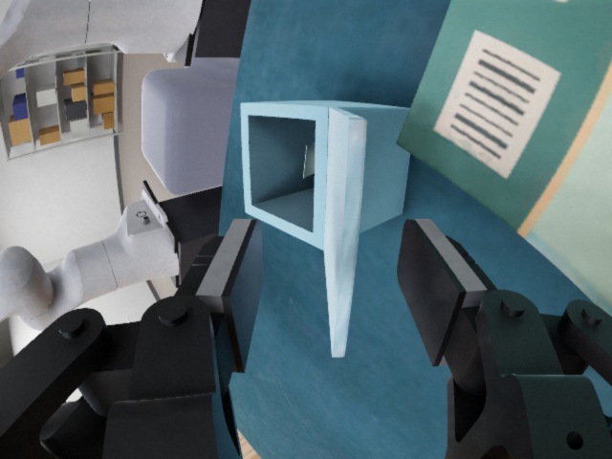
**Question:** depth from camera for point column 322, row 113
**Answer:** 130 mm

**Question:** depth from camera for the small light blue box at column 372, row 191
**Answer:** 171 mm

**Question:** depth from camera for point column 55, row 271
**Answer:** 517 mm

